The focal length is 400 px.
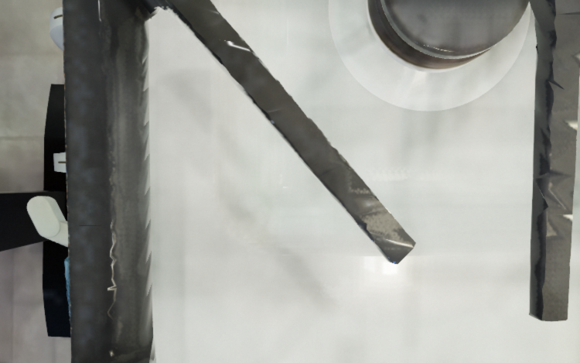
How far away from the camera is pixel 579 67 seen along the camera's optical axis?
93 millimetres

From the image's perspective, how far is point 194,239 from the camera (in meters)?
0.18

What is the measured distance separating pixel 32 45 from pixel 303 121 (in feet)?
4.09

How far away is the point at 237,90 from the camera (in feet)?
0.63

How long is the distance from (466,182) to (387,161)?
0.04m

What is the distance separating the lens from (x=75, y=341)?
0.337 feet

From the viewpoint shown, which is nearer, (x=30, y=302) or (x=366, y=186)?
(x=366, y=186)

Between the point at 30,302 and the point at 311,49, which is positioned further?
the point at 30,302

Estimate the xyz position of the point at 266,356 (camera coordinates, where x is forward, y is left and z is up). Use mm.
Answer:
(180, 11, -81)

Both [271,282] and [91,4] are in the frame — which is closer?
[91,4]

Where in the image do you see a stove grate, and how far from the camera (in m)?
(130, 1), 0.109 m

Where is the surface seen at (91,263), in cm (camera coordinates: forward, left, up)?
(10.3, 5.2, -2.2)

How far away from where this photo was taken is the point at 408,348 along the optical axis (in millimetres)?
184

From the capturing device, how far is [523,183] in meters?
0.22

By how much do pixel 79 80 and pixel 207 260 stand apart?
9.9 cm

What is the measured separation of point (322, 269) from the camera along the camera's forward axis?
0.598 feet

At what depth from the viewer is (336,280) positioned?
0.18 metres

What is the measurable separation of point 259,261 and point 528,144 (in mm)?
153
